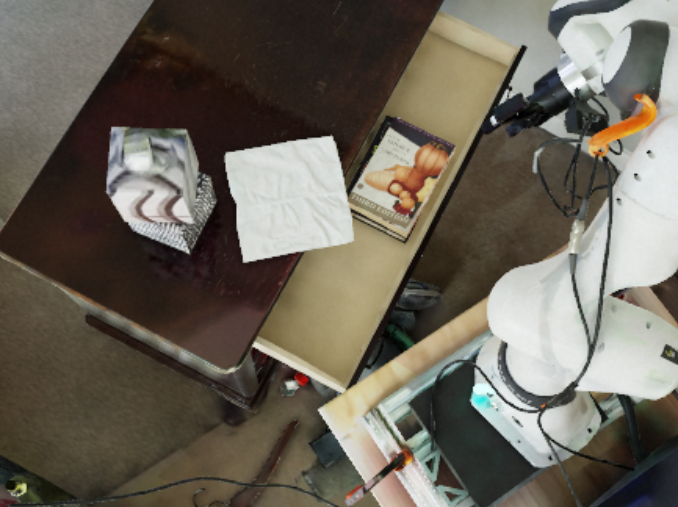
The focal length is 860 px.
Pixel <279, 127> vs the tissue box near <151, 185>: is the first one farther from the camera? Yep.
How much distance lies between the white square sheet near <293, 204> and the tissue box near <151, 185>, point to point? Around 0.34 metres, point to point.
Depth to the white square sheet near <293, 204>, please. Depth: 1.54 metres.
Tell me by how much pixel <321, 443> is farther from the camera than pixel <190, 221>. Estimated 0.71 metres.
What's the depth of the book near <385, 190> in this frame? 1.63 metres.
Compute the depth of pixel <152, 108> in camera coordinates. Its depth is about 1.58 metres.
Please compare pixel <304, 105> and pixel <406, 296> and say which is nearer to the camera. Looks like pixel <304, 105>.
